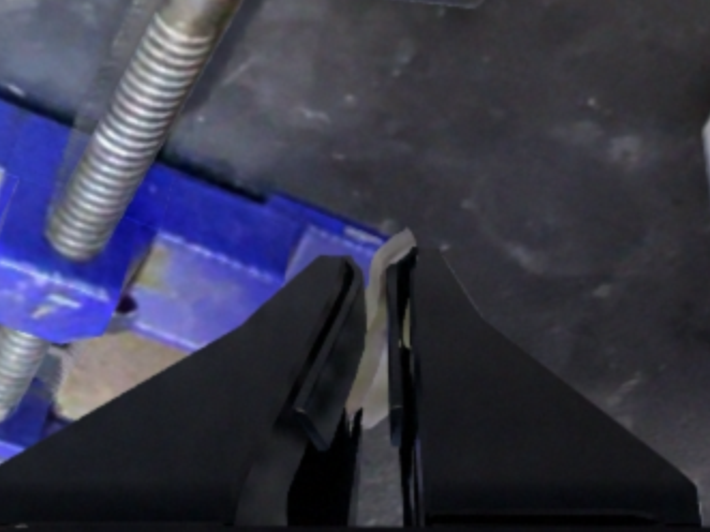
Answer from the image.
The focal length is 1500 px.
Q: How far is point (123, 131) from me, looking through this camera? (in centimeters)
A: 30.6
Q: Taking point (477, 329) as the reference, how far behind it is point (121, 142) in depth? (in centimeters)
A: 15.9
Q: Measure the straight-line distance from point (121, 142) to point (123, 131). (in centimeters)
A: 0.3
Q: For point (470, 481) and point (24, 275), whose distance to the camera is larger?
A: point (24, 275)
Q: Which is the far one, point (3, 518) or point (228, 337)?
A: point (228, 337)
